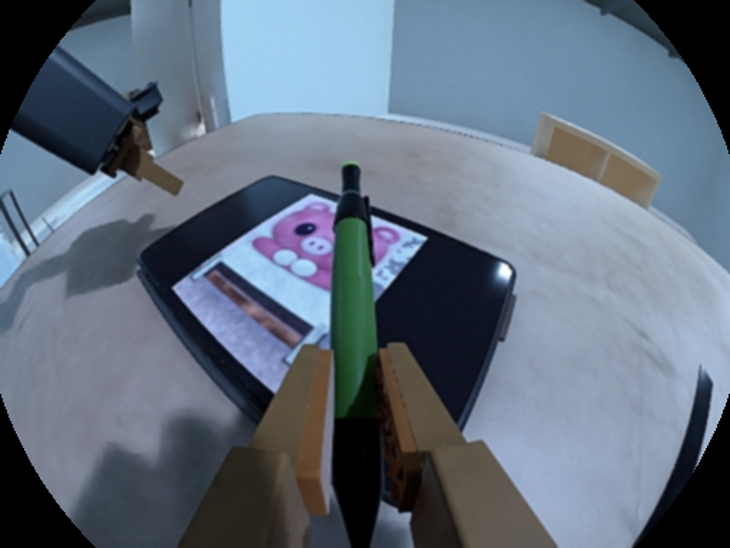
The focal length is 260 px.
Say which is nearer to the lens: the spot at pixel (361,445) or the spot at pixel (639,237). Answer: Should be the spot at pixel (361,445).
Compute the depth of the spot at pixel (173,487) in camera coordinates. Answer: 7.3 cm from the camera.
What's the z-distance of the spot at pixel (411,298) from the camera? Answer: I'd say 14.4 cm.
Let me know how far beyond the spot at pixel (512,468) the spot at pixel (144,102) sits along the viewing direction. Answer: The spot at pixel (144,102) is 2.4 cm farther back.
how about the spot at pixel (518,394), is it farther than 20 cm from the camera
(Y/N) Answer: N
